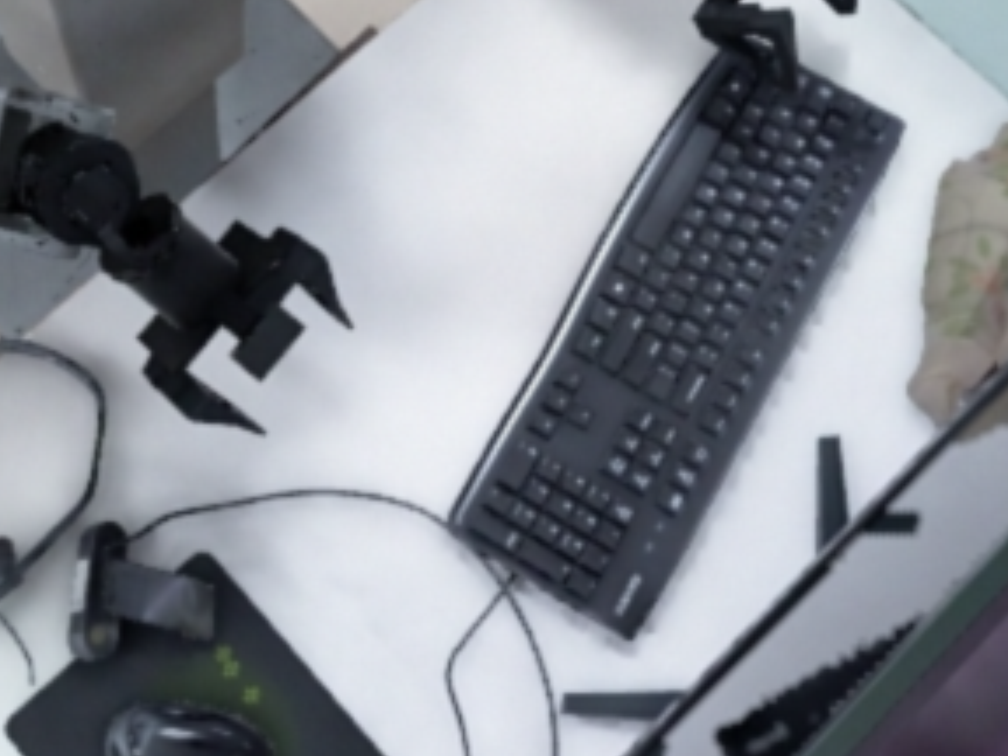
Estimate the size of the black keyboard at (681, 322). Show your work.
Physical size: about 44.6 cm
Endpoints: (537, 587), (817, 73)
Size in the image = sqrt((817 - 537)^2 + (587 - 73)^2) = 585 px
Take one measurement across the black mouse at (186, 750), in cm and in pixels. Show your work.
Physical size: about 11.0 cm
Endpoints: (105, 750), (273, 750)
Size in the image = 273 - 105 = 168 px
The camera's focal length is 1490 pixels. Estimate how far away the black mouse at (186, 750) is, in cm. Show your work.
Distance = focal length * physical size / size in the image = 1490 * 11.0 / 168 = 97.6 cm
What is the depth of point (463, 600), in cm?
103.5
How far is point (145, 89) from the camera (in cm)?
124.4
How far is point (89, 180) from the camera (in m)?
0.85
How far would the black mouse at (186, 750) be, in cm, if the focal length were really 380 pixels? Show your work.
Distance = focal length * physical size / size in the image = 380 * 11.0 / 168 = 24.9 cm
